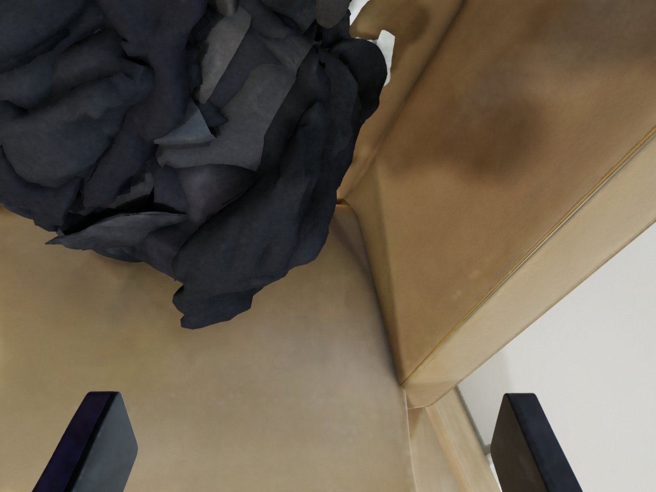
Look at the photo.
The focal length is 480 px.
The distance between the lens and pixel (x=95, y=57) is 11 inches.
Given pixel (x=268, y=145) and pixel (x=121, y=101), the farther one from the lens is pixel (x=268, y=145).
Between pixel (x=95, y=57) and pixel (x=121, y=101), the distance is 1 inch.
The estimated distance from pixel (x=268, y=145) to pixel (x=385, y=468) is 16 inches.
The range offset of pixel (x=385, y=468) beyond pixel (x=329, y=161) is 6 inches.
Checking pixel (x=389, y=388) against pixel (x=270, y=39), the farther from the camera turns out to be pixel (x=389, y=388).
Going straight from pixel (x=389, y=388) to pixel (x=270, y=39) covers 17 inches.
